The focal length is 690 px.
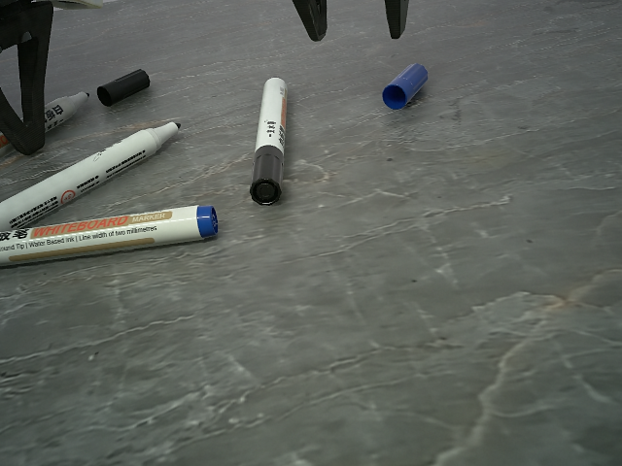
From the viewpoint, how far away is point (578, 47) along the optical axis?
40.8 cm

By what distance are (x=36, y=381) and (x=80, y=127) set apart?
0.234m

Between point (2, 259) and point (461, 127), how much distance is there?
21.4 centimetres

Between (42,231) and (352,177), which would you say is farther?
(352,177)

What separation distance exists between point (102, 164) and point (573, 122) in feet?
0.737

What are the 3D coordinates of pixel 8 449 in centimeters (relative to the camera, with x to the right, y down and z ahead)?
(-8.5, 6.1, 19.3)

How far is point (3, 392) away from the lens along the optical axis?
21.5cm

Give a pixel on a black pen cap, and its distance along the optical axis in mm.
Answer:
(269, 178), 288 mm

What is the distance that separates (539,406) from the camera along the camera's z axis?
178 millimetres

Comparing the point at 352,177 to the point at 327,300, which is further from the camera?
the point at 352,177

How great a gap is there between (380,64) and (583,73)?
122mm

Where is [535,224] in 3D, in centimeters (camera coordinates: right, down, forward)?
(8.2, -0.3, 25.2)

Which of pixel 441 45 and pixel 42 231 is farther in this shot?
pixel 441 45

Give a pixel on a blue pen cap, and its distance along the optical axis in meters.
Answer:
(415, 76), 0.372 meters

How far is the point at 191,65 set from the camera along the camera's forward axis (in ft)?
1.629

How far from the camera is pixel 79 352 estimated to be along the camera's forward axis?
0.227m

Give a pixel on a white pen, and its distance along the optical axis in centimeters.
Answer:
[273, 123], 33.9 centimeters

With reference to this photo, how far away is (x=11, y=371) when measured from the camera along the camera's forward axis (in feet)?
0.735

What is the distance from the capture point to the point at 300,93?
0.410 metres

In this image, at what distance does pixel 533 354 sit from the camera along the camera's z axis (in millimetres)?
195
